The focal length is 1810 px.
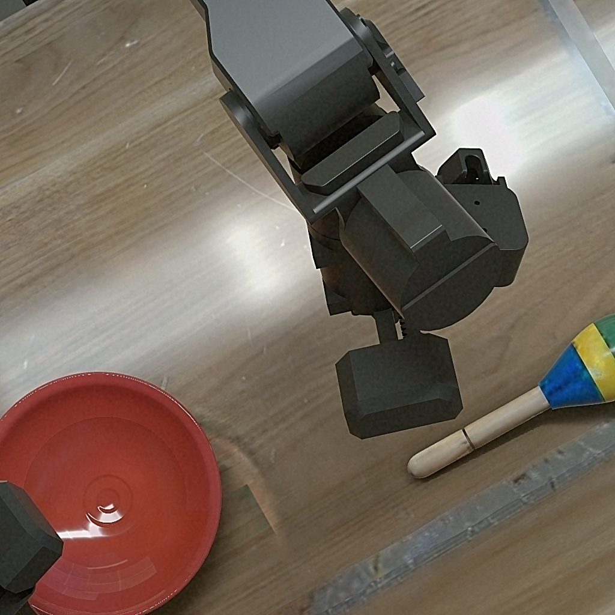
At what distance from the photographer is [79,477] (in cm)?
122.7

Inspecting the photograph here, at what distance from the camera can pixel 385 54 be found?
87.2 cm

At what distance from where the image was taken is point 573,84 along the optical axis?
1.255 meters

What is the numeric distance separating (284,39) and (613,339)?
414 millimetres

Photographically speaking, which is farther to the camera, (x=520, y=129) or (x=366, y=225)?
(x=520, y=129)

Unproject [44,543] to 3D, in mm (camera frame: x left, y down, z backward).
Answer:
(151, 135, -1037)

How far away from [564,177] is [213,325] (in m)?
0.262

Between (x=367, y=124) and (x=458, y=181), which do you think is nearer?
(x=367, y=124)

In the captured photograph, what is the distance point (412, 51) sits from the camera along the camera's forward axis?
126.5 centimetres

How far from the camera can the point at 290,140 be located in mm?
855

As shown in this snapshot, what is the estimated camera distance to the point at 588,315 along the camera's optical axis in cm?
123.1

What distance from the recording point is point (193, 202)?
1258mm

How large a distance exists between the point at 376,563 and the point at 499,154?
293 mm

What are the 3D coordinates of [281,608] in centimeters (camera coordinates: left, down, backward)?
(1.8, 20.2, -121.4)

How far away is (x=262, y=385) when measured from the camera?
1237mm

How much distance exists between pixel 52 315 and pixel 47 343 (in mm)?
20

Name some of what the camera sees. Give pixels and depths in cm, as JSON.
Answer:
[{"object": "multicoloured maraca", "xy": [570, 384], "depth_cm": 118.6}]

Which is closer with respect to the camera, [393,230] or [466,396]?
[393,230]
